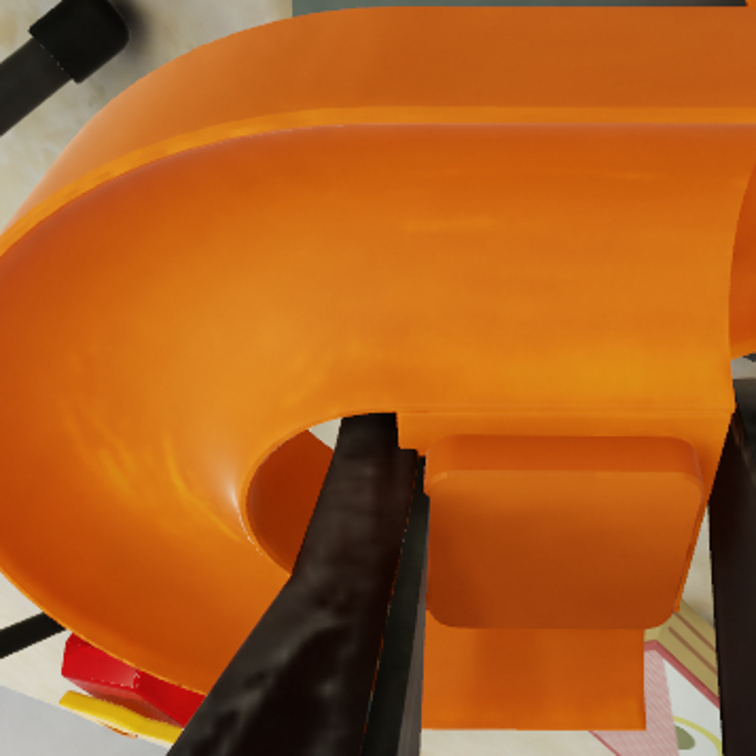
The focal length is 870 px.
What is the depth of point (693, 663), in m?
0.27
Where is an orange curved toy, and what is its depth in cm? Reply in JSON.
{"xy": [481, 253], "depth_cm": 8.2}
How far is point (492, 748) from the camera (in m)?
0.41
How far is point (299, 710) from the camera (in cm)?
6.3
